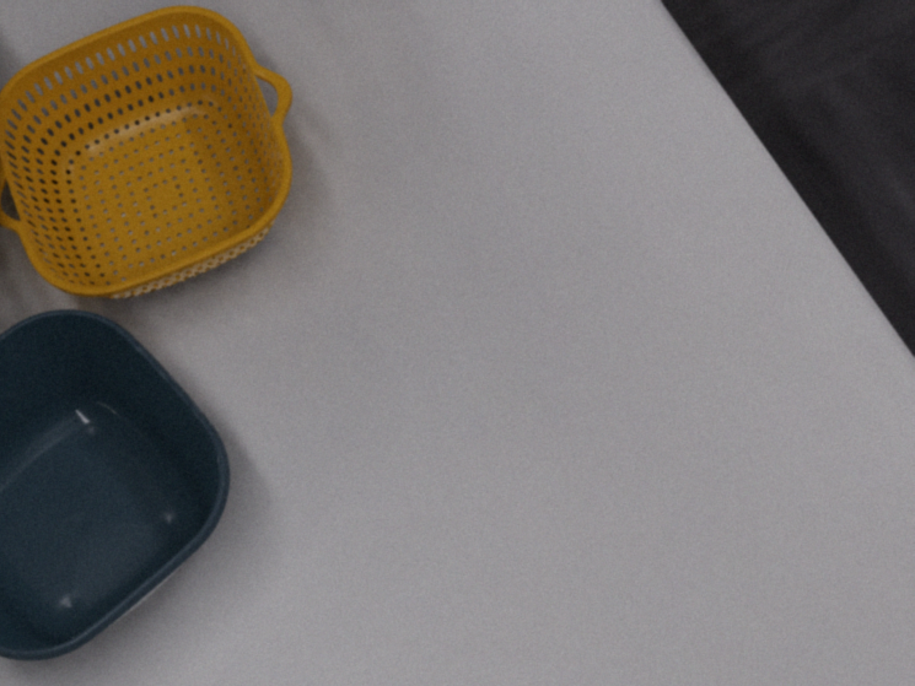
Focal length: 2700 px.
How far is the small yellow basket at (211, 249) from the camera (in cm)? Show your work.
Actual span: about 13.7 cm
Edge pixels: (92, 34), (192, 277)
Span in pixels = sqrt((192 - 92)^2 + (277 - 34)^2) = 263 px
Depth = focal length * actual span / span in pixels = 2700 * 13.7 / 263 = 140.6 cm
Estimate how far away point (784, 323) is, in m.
1.290
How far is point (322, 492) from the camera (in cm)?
130.8
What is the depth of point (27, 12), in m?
1.432
